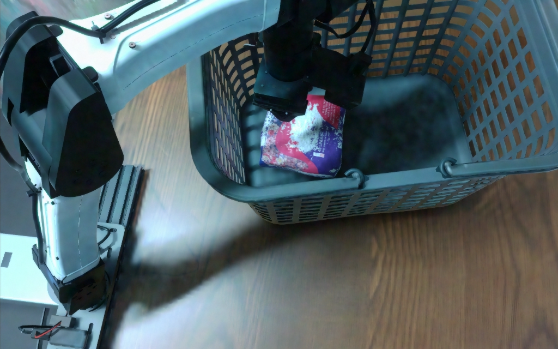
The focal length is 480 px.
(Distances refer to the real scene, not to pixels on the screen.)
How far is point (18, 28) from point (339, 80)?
38.3 cm

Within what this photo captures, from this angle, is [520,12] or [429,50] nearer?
[520,12]

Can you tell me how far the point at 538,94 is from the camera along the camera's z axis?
2.765ft

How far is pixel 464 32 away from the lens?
28.00 inches

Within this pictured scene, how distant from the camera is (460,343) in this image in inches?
27.60

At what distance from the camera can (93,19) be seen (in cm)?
36.7

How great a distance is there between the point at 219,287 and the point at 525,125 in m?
0.581

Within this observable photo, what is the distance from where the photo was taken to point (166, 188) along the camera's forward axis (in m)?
0.796

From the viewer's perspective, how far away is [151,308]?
72.8cm

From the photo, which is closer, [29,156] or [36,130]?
[36,130]

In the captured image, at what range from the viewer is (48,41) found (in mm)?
358

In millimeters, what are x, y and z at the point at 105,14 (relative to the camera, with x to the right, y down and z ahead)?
(-132, -122, 366)

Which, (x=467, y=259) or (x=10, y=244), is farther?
(x=10, y=244)

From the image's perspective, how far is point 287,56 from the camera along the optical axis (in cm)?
53.2

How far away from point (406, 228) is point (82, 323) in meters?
0.507

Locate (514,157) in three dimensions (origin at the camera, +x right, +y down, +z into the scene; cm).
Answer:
(31.0, -2.3, 63.3)

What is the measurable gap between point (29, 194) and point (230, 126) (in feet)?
1.002
